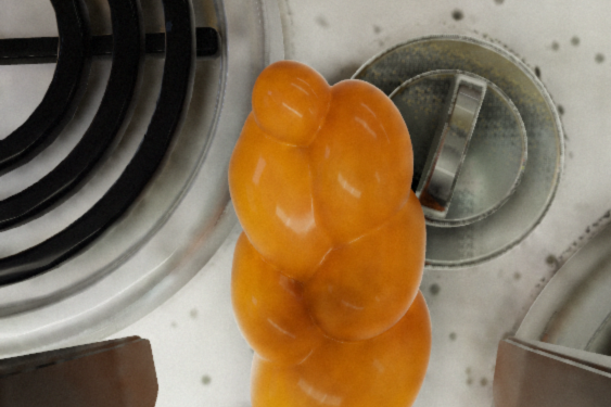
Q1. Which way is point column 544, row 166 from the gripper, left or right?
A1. Right

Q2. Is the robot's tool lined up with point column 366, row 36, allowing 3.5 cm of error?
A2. Yes

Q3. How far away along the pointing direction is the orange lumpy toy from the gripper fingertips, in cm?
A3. About 3.2 cm

